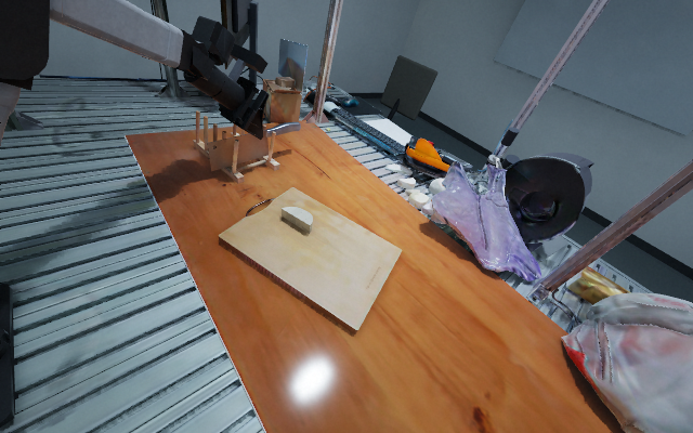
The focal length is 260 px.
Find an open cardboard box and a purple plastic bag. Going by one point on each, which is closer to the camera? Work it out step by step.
Open cardboard box: pixel (289, 109), depth ≈ 99.2 cm
Purple plastic bag: pixel (463, 211), depth ≈ 66.8 cm
Comparison: 66.8 < 99.2
Closer to the camera: purple plastic bag
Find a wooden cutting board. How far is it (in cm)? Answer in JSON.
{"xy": [354, 253], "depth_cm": 58.3}
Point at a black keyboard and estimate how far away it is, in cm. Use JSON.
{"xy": [376, 134], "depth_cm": 108.7}
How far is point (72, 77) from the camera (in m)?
0.874
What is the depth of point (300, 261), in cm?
53.2
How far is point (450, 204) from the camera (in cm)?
67.2
